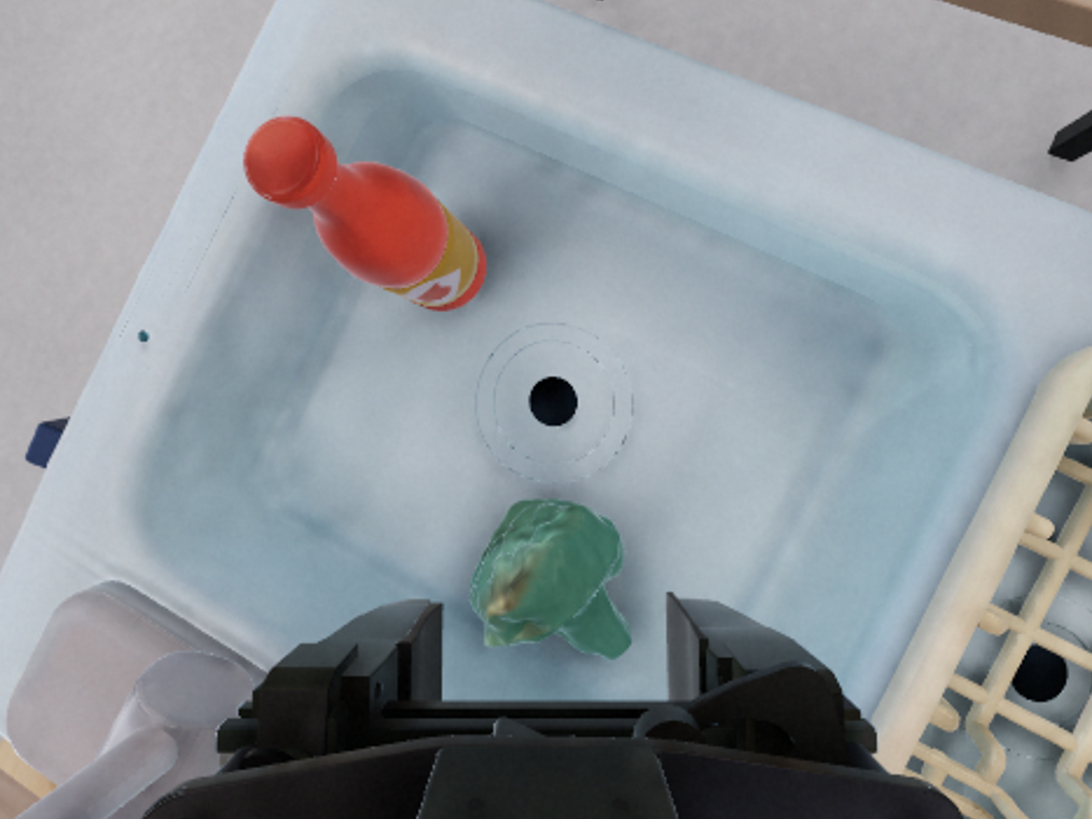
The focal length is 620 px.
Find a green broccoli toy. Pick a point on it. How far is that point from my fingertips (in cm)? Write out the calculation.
Where the fingertips would meet: pixel (546, 646), depth ~ 14.0 cm
Green broccoli toy: pixel (550, 562), depth ~ 17.6 cm
Forward = object depth - fingertip depth = 17.6 - 14.0 = 3.6 cm
Right of the fingertips ~ 0.1 cm
Down from the fingertips ~ -0.7 cm
Straight-line distance = sqrt(forward**2 + right**2 + down**2) = sqrt(3.6**2 + 0.1**2 + (-0.7)**2) = 3.7 cm
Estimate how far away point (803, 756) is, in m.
0.086
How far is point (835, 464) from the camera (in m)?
0.204
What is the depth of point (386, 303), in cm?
23.6
